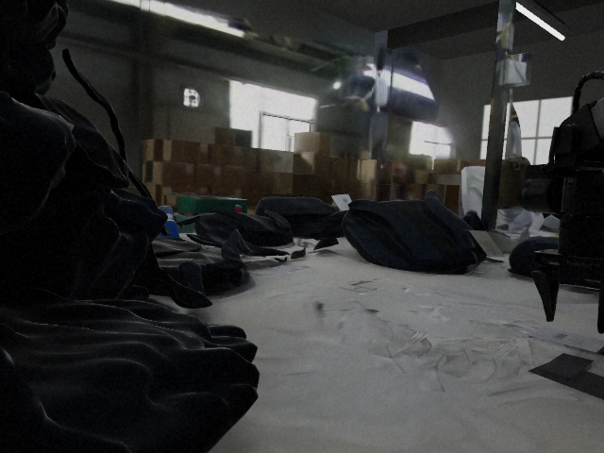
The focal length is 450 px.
the narrow dark grey tag at (574, 366) z-depth:
60.5 cm
the point at (245, 219) depth value:
160.4 cm
lens-to-navy bag at (365, 227) distance:
143.1 cm
the point at (22, 370) distance to camera:
22.3 cm
depth order the point at (584, 376) vs the point at (172, 251) - farther:
the point at (172, 251)
the point at (81, 262)-the point at (563, 282) closer to camera:
the point at (81, 262)
the point at (83, 422) depth from viewpoint:
18.6 cm
